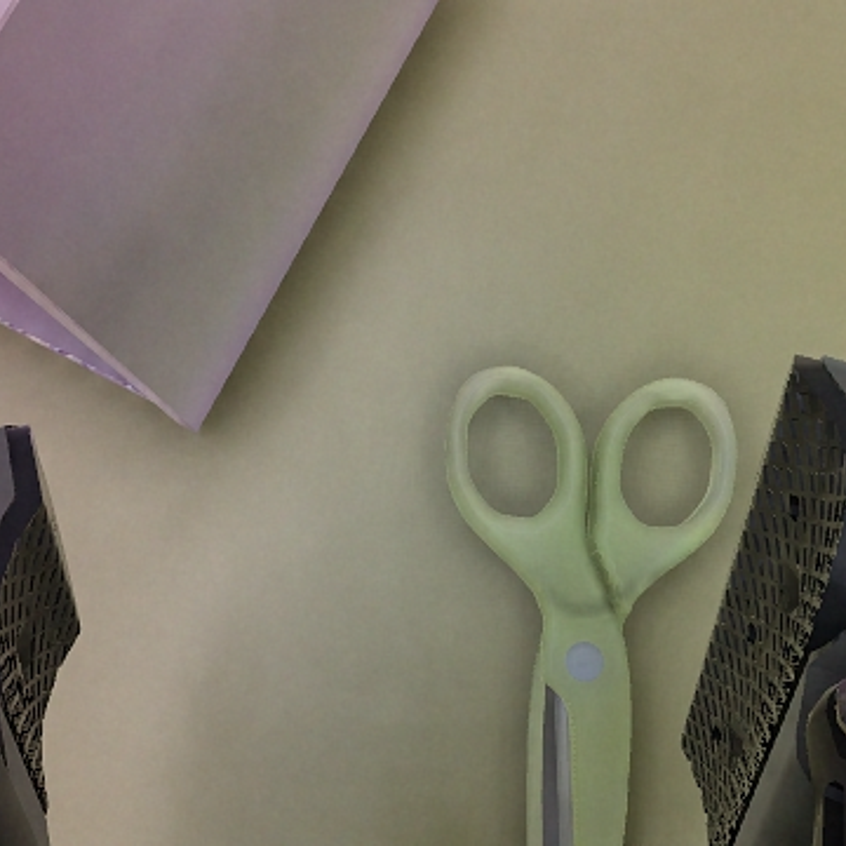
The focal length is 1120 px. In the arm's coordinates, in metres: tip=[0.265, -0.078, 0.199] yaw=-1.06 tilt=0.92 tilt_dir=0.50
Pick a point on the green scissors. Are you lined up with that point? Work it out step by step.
Green scissors: pixel (574, 682)
Where the gripper would land if lowered vertically: (401, 517)
Error right in the image: about 0.036 m
Error up in the image: about -0.034 m
Image right, in the arm's axes = (cos(yaw), sin(yaw)) = (cos(-1.06), sin(-1.06)) = (0.489, -0.872)
Image up, in the arm's axes = (-sin(yaw), cos(yaw)) = (0.872, 0.489)
Move = error right * image right + error up * image up = 0.036 * (0.489, -0.872) + (-0.034) * (0.872, 0.489) = (-0.012, -0.048) m
Goal = tip + move = (0.265, -0.078) + (-0.012, -0.048) = (0.253, -0.126) m
Distance to move = sqrt((-0.012)^2 + (-0.048)^2) = 0.049 m
Lined up (within 0.02 m)? 0.049 >= 0.02, so no
